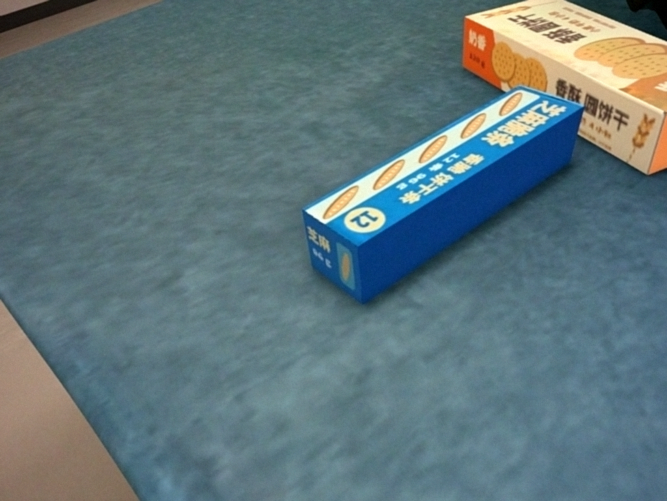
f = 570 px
<question>what depth is the point at x=448, y=169 at
Answer in a sentence.</question>
<answer>Along the camera's viewing axis, the point at x=448, y=169 is 0.354 meters out.</answer>
<question>what depth is the blue biscuit box at x=359, y=250 at
Answer in a sentence.</question>
<answer>The camera's distance to the blue biscuit box at x=359, y=250 comes out to 0.311 meters.</answer>
<question>Which of the point at x=503, y=21 and the point at x=28, y=485 is the camera farther from? Answer in a sentence.</question>
<answer>In this photo, of the point at x=503, y=21 and the point at x=28, y=485, the more distant one is the point at x=28, y=485.</answer>
